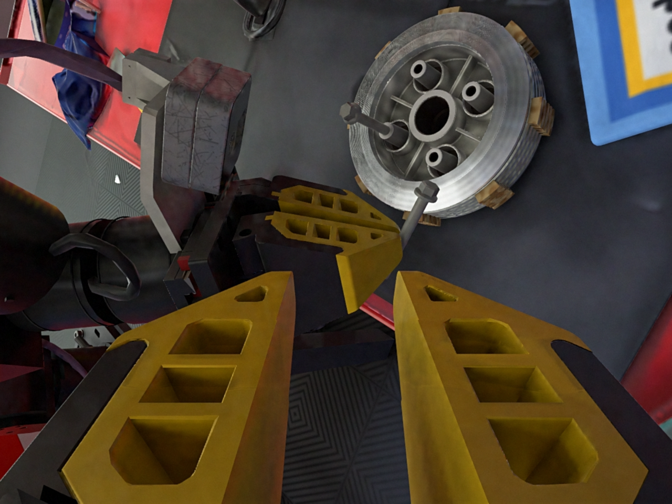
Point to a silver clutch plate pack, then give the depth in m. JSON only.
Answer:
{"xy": [400, 79], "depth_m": 0.282}

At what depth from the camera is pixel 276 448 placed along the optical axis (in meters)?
0.086

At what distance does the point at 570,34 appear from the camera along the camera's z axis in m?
0.243

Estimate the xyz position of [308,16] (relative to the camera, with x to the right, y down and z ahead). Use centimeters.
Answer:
(-2.1, -18.4, 37.0)

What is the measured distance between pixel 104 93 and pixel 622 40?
1.881ft

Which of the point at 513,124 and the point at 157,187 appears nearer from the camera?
the point at 157,187

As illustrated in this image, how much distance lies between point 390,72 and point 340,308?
14.4cm

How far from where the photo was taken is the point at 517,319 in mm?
82

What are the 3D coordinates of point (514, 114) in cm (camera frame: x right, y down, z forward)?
(8.5, -6.6, 22.6)

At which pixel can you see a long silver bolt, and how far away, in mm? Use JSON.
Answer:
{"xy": [426, 190], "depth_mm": 214}

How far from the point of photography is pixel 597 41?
229 millimetres

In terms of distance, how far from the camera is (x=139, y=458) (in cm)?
6.3

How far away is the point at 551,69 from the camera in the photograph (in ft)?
0.813

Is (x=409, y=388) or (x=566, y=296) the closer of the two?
(x=409, y=388)

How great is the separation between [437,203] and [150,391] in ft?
0.667

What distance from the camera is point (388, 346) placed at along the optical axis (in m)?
0.864

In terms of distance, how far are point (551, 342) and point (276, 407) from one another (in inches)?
1.89

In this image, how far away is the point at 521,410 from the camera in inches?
2.42
